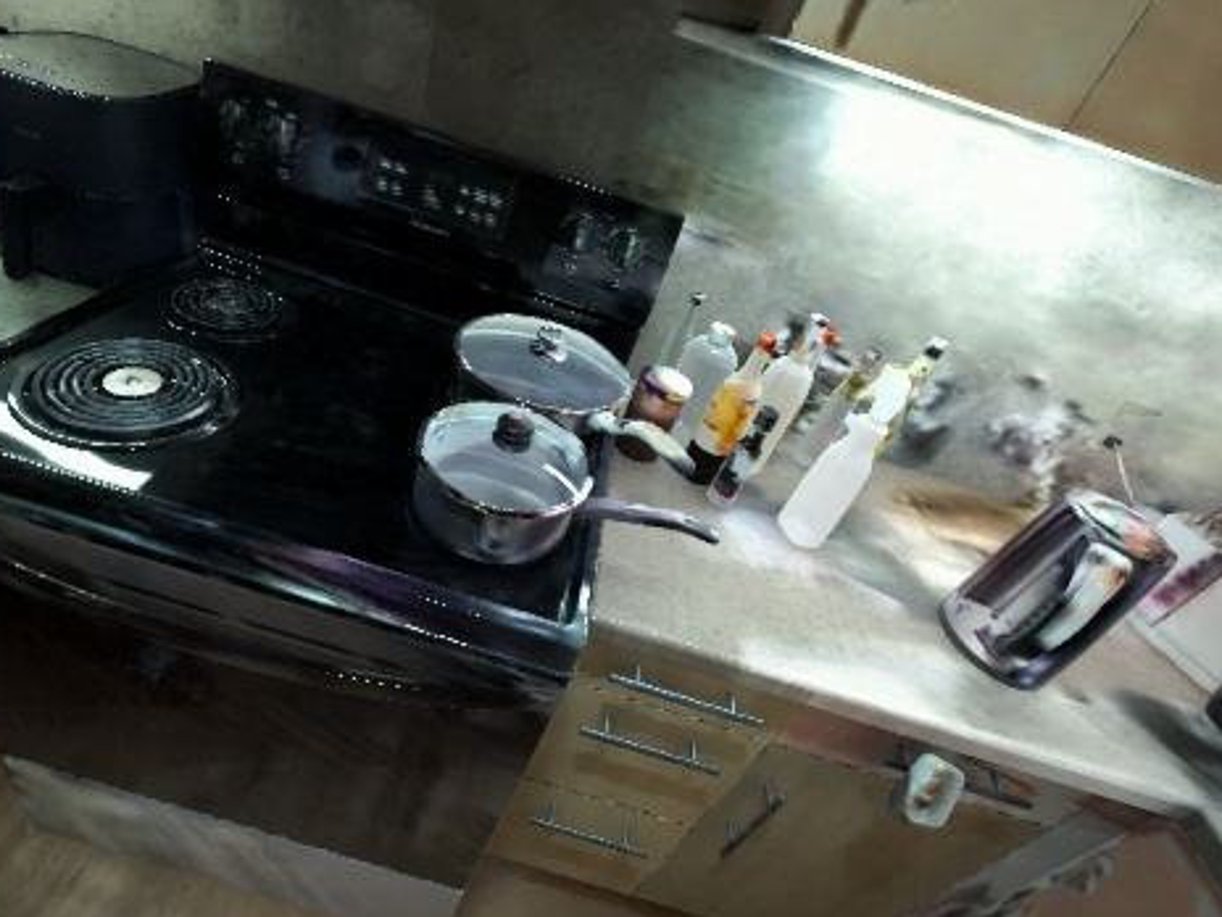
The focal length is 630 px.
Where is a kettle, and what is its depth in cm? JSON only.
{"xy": [1091, 552], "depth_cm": 72.3}
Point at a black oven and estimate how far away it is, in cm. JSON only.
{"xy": [14, 620], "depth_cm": 74.5}
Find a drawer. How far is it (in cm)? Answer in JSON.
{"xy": [543, 844], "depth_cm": 112.7}
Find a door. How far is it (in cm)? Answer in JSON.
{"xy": [809, 812], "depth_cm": 94.2}
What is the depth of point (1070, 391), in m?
1.110
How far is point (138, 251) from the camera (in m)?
0.957
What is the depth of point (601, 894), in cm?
128.6
